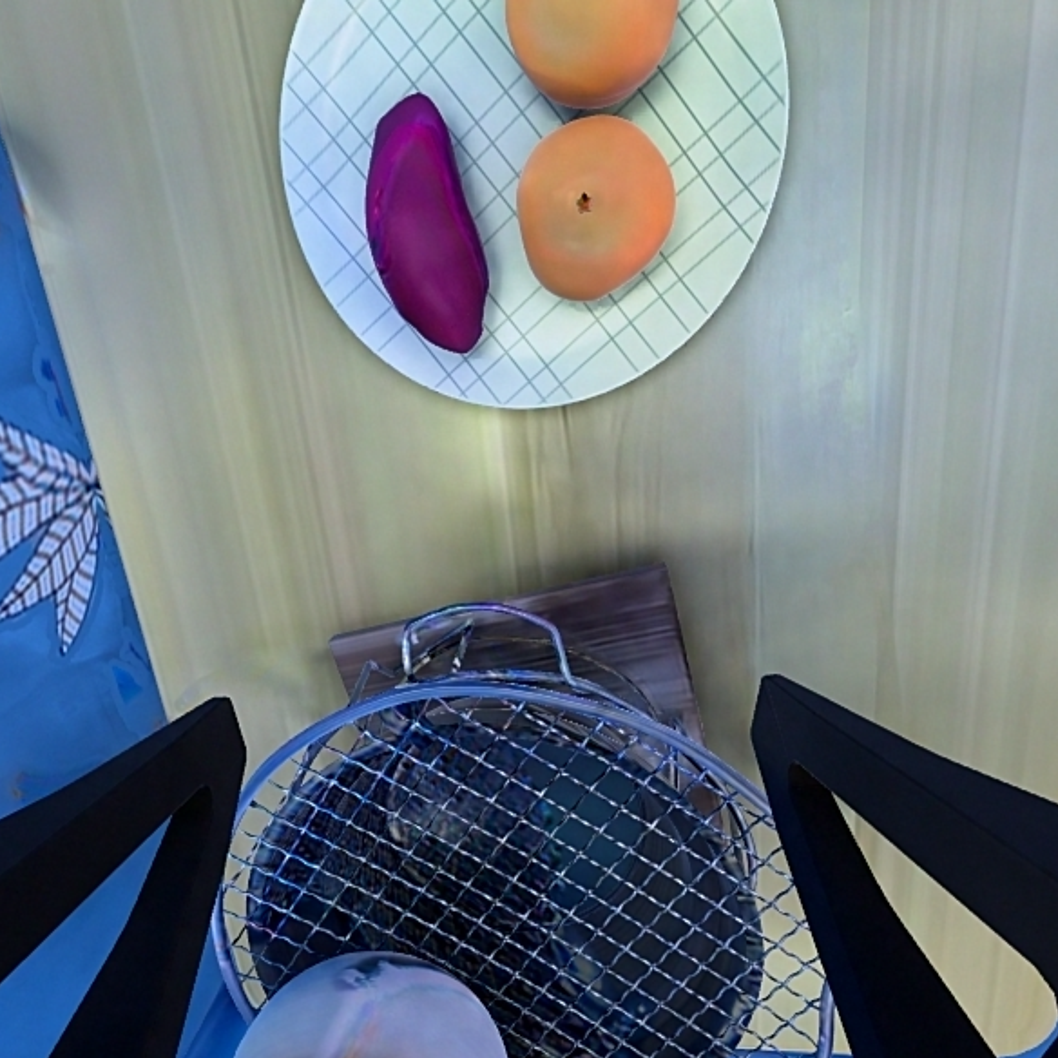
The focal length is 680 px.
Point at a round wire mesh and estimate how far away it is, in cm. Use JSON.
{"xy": [229, 973], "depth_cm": 30.4}
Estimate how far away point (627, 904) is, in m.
0.393
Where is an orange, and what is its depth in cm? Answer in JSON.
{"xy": [586, 236], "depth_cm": 30.2}
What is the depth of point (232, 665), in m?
0.468
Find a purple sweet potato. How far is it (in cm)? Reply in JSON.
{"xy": [412, 196], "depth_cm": 31.6}
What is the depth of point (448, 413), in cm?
39.5
